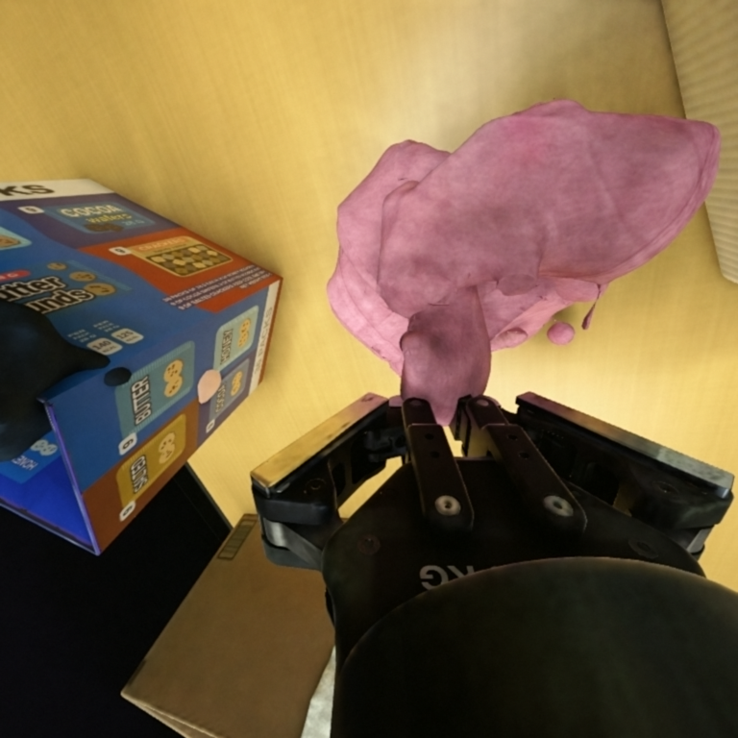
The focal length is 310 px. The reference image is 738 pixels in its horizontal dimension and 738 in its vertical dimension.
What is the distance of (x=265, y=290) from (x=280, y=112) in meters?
0.145

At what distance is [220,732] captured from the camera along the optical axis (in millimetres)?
331

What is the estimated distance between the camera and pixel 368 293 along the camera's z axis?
0.679ft

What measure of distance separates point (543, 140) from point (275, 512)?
153 millimetres

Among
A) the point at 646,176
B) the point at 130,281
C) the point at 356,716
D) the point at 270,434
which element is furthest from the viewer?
the point at 270,434

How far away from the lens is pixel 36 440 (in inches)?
6.16

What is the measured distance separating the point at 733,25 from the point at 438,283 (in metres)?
0.185

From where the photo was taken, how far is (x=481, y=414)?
0.390 ft

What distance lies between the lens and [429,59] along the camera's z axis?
0.215 metres

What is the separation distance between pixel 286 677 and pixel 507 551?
442mm

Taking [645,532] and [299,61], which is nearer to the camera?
[645,532]

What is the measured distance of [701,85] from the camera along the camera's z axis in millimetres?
174

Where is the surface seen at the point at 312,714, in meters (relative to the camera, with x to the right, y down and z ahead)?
(-0.056, 0.347, 0.311)

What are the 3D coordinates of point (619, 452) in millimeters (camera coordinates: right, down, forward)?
(78, 26, 97)

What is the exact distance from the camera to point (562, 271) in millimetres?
133

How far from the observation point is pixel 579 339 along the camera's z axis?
0.928 feet

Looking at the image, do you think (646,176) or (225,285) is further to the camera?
(225,285)
